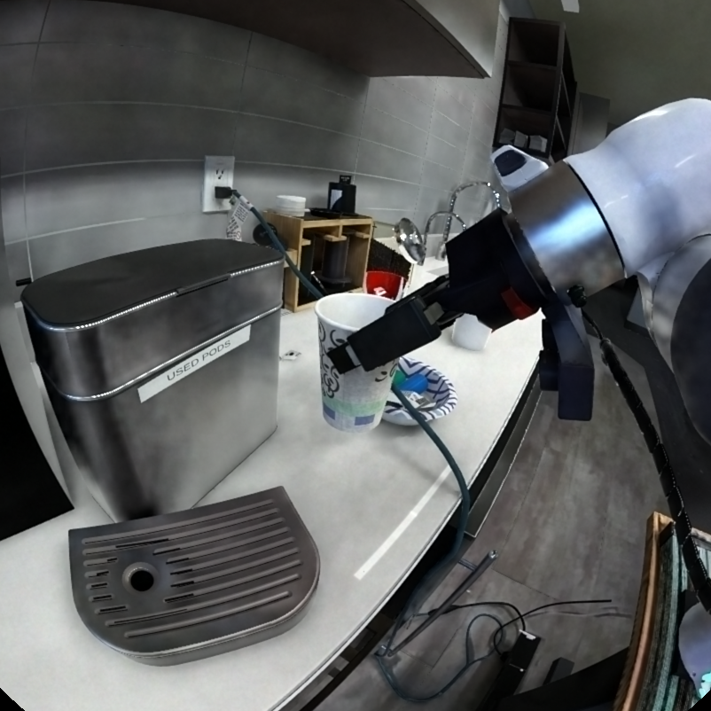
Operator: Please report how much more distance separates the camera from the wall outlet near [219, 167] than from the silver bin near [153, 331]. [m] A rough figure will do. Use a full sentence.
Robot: From the viewpoint, the wall outlet near [219, 167] is farther than the silver bin near [153, 331] by approximately 0.37 m.
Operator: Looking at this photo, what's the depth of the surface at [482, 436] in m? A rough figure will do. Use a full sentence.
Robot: The distance from the camera to the surface at [482, 436] comes out to 0.45 m.
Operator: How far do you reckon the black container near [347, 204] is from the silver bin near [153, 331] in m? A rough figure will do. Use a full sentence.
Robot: The Euclidean distance from the black container near [347, 204] to the silver bin near [153, 331] measures 0.67 m.
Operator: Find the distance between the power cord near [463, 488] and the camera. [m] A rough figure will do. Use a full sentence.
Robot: The range from the camera to the power cord near [463, 488] is 0.35 m.
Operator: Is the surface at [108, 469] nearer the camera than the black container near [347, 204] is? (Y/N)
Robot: Y
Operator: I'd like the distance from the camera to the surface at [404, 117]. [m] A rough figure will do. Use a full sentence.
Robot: The surface at [404, 117] is at a depth of 0.94 m.
